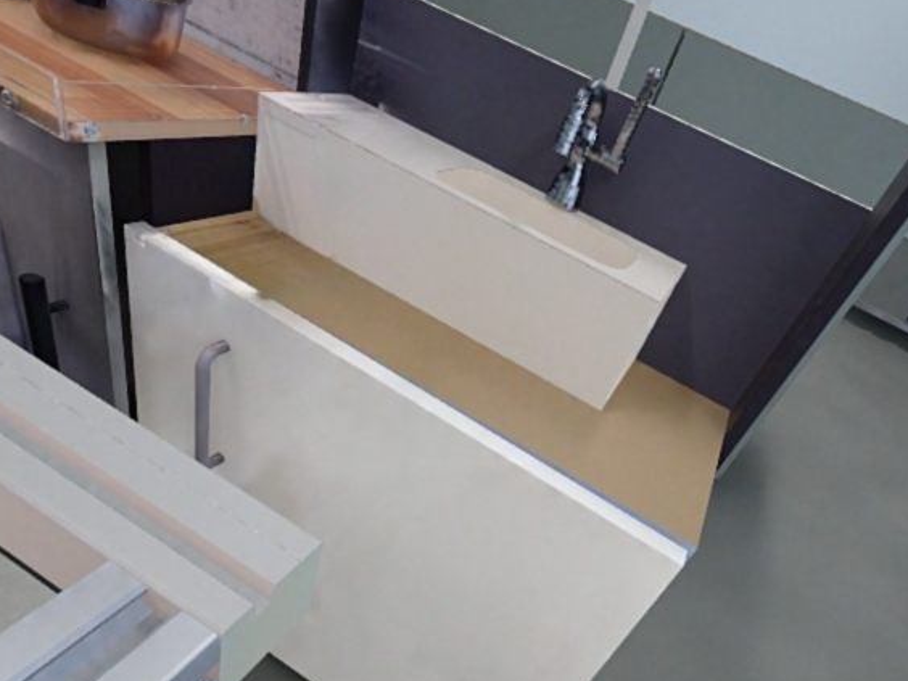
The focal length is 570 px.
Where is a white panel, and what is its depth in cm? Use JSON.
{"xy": [430, 528], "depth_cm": 42.4}
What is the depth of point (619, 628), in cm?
39.2
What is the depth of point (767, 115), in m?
0.86
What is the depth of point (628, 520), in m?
0.36
